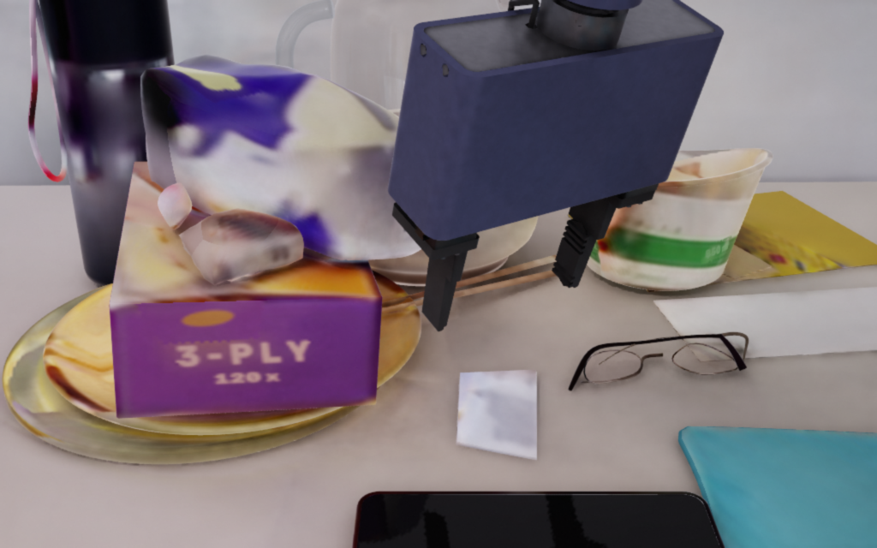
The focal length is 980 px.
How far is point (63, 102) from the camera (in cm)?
65.8
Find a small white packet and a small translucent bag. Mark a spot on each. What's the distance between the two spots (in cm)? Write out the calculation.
Small white packet: at (496, 408), depth: about 56.2 cm
Small translucent bag: at (211, 248), depth: about 50.6 cm
Difference across the image: about 17.6 cm
Depth difference = 56.2 - 50.6 = 5.6 cm
Total distance = sqrt(difference across the image^2 + depth difference^2) = sqrt(17.6^2 + 5.6^2) = 18.5 cm
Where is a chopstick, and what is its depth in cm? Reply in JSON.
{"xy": [516, 281], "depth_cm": 70.8}
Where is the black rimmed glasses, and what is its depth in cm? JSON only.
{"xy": [596, 364], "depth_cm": 60.4}
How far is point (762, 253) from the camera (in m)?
0.771
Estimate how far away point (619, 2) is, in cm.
39.8
